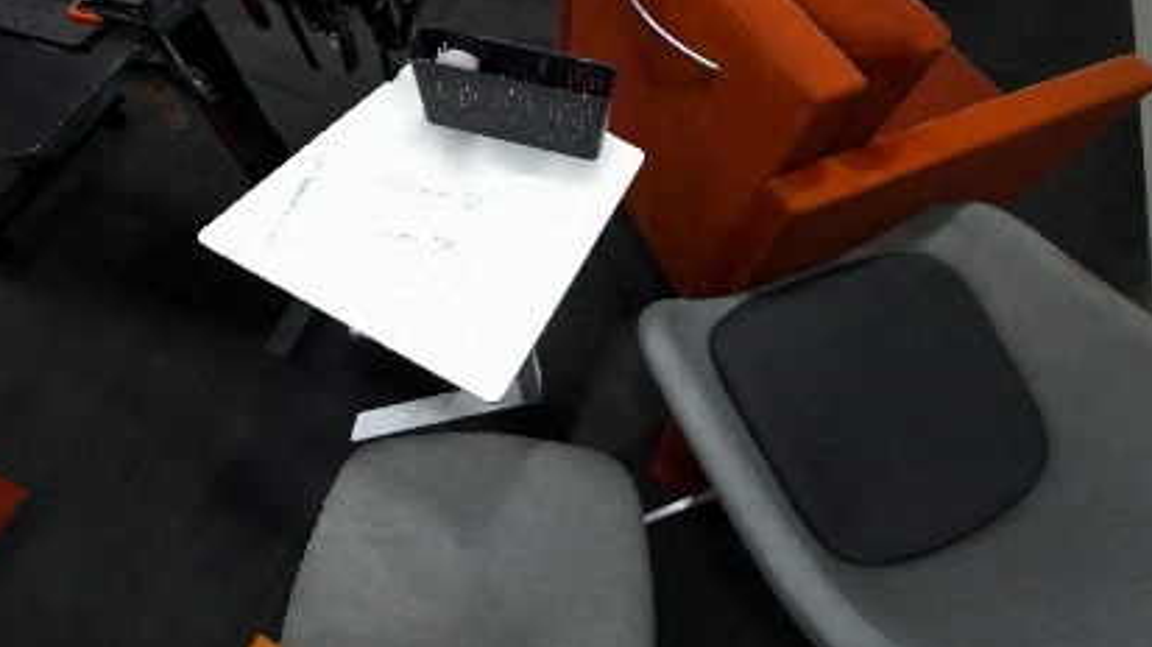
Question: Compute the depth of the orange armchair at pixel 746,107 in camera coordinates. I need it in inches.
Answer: 30.5

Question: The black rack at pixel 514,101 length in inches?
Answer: 10.0

